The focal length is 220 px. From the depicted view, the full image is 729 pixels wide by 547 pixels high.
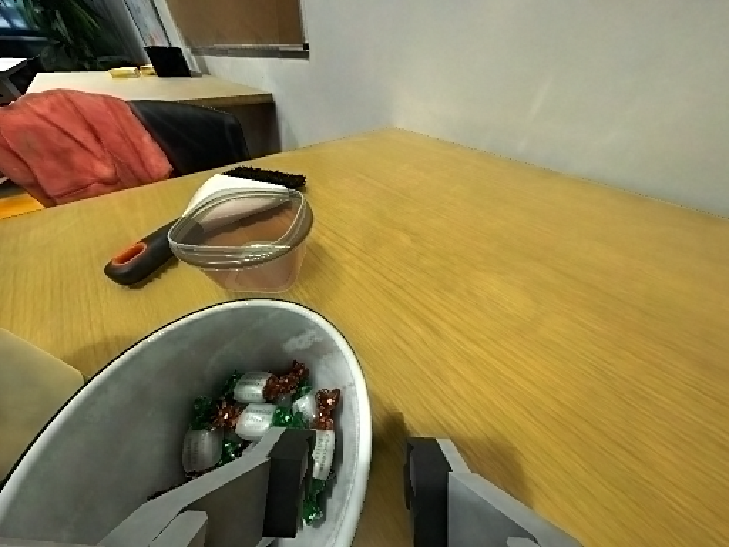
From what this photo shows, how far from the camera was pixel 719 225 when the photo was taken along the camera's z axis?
34.8cm

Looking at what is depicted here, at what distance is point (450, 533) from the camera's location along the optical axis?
0.172 ft

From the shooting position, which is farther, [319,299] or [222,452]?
[319,299]

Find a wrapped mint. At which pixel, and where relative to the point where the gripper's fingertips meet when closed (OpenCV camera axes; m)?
[271, 386], offset (-0.059, 0.012, 0.067)

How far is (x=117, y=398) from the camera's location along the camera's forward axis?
9.7 cm

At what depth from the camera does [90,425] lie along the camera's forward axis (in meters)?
0.089

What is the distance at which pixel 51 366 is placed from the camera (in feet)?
0.414

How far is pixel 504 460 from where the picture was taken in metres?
0.144

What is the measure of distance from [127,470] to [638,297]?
449 millimetres

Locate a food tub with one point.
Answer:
(271, 259)

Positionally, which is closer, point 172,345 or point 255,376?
point 172,345

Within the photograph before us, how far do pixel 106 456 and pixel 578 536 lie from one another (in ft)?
0.806

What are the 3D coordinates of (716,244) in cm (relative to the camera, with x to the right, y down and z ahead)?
(51.3, -4.2, 31.4)

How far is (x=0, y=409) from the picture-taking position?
0.334 ft

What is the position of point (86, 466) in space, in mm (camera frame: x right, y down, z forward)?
(-112, 78, 87)

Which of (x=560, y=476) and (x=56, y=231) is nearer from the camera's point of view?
(x=560, y=476)

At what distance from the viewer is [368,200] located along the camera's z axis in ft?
1.255

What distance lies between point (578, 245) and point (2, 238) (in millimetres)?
791

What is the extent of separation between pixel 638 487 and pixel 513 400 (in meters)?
0.075
